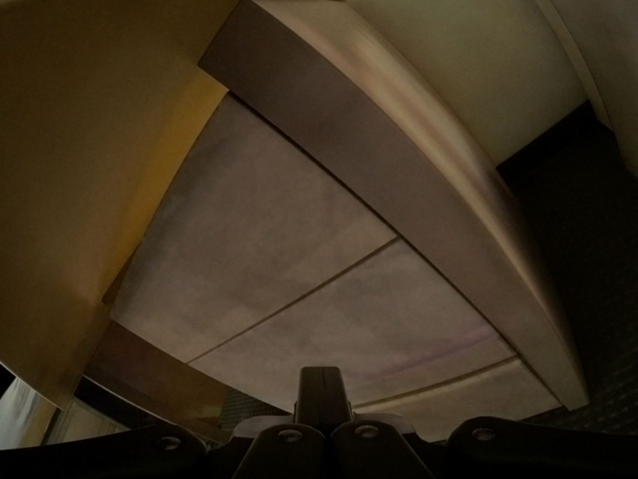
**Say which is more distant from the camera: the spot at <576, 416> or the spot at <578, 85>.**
The spot at <578, 85>

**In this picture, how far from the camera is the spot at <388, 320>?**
0.269 m

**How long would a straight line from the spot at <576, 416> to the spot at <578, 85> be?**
0.854 m

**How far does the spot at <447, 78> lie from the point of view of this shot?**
0.725 m

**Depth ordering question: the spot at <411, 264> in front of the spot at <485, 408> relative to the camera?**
Yes

